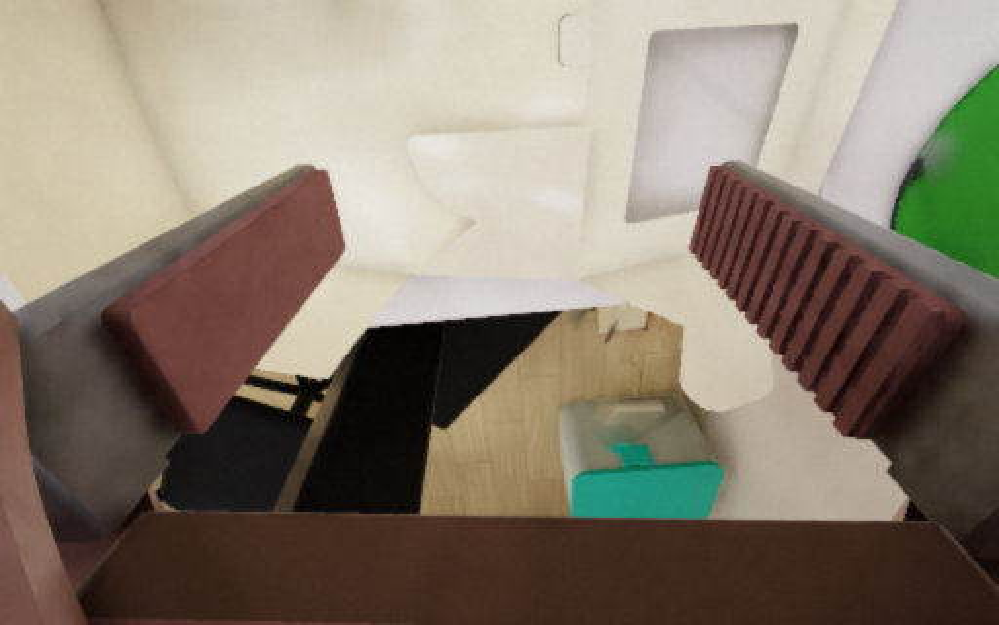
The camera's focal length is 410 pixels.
1. How far to the left or right of where the gripper is pointing is pixel 141,192, in centimetres? Answer in a sentence.
Lining my fingers up with pixel 141,192 takes a sideways move of 18.0 centimetres to the left.
2. How far to the left or right of where the gripper is pointing is pixel 447,192, in centimetres? Answer in a sentence.
Lining my fingers up with pixel 447,192 takes a sideways move of 2.8 centimetres to the left.
3. How far to the left or right of where the gripper is pointing is pixel 500,245, in centimetres? Answer in a sentence.
Lining my fingers up with pixel 500,245 takes a sideways move of 0.5 centimetres to the left.
4. How much further along its pointing direction must the tool tip go to reach the level of pixel 141,192, in centimetres? Answer in a sentence.
Along where the gripper points, the separation between its tips and pixel 141,192 is 8.8 centimetres.
5. Does the TCP fall short of pixel 447,192 after 10 centimetres along its heading? Return a boolean.
False
6. how much further forward from the jaw tips to pixel 500,245
Answer in centimetres. Answer in a sentence.
In the pointing direction, the distance still to close between the jaws and pixel 500,245 is 7.1 centimetres.
